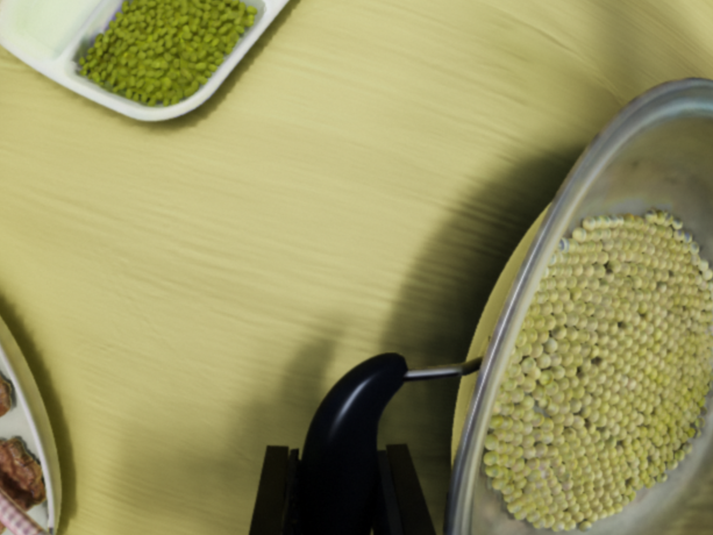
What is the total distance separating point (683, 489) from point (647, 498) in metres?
0.030

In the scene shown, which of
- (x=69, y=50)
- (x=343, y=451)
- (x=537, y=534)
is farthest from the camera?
(x=537, y=534)

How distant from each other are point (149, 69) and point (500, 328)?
18.1cm

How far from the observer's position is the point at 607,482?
193mm

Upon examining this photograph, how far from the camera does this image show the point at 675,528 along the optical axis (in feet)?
0.588

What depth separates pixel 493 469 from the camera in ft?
0.580

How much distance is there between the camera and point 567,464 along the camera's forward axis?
19.1 cm

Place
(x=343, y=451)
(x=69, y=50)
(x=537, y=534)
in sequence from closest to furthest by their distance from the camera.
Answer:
(x=343, y=451) → (x=69, y=50) → (x=537, y=534)

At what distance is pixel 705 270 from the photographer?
0.197 metres

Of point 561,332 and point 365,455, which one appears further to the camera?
point 561,332

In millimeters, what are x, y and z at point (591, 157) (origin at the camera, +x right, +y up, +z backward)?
(68, 30, -104)

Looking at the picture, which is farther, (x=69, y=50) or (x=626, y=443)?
(x=626, y=443)

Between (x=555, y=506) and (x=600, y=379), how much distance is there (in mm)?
75

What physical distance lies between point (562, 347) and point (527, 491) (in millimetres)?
78

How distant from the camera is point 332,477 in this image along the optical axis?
0.101 meters

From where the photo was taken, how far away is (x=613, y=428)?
193 mm

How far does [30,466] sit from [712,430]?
417 mm

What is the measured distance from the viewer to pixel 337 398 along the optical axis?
0.102 meters

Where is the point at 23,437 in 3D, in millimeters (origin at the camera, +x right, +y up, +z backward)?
(-174, -95, -159)

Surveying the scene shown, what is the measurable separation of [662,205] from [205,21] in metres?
0.260

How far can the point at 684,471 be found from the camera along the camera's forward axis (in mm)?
200

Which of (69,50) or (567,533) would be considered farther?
(567,533)

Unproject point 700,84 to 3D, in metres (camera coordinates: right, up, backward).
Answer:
(0.137, 0.068, -0.113)
